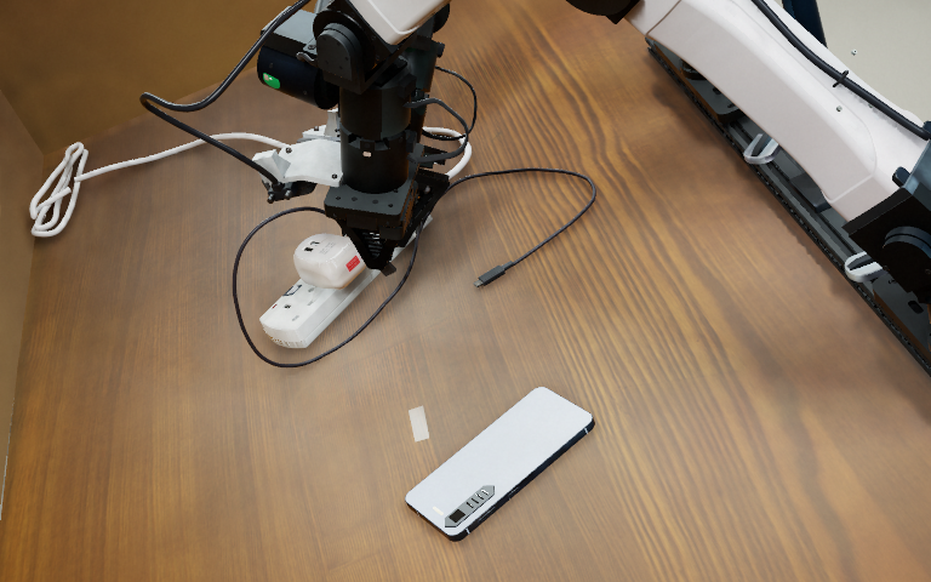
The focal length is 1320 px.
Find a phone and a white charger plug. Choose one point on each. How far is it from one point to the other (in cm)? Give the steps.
Phone: pixel (484, 464), depth ≈ 100.6 cm
White charger plug: pixel (340, 258), depth ≈ 122.0 cm
Gap in the image plane ≈ 20.9 cm
Depth gap = 122.0 − 100.6 = 21.4 cm
Total distance = √(gap in the image plane² + depth gap²) = √(20.9² + 21.4²) = 29.9 cm
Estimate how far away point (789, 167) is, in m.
1.15
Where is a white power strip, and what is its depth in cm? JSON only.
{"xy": [325, 304], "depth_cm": 123.1}
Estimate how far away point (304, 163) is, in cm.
111.7
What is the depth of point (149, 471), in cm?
116.1
